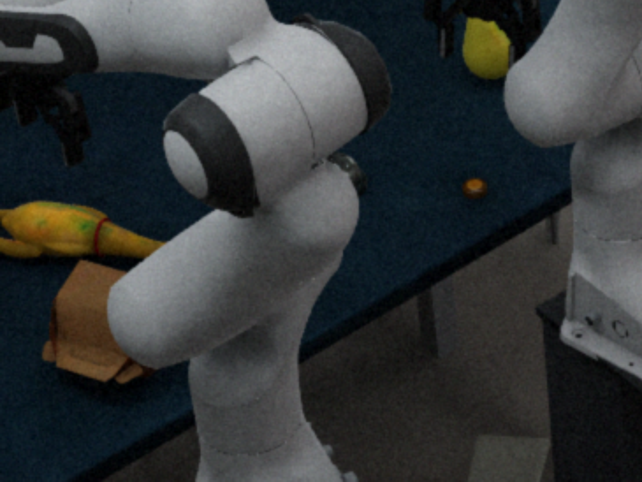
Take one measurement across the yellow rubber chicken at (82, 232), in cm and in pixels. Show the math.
True size ≈ 6.0 cm
Edge pixels: (82, 206), (82, 255)
Apparent size = 255 − 206 = 49 px
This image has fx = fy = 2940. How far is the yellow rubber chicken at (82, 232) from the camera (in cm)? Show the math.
Depth = focal length × true size / apparent size = 2940 × 6.0 / 49 = 360.0 cm
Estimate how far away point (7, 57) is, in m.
2.824
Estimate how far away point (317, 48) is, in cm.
263.4
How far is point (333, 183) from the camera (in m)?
2.666
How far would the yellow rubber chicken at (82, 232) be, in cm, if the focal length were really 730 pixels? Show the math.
Depth = focal length × true size / apparent size = 730 × 6.0 / 49 = 89.4 cm
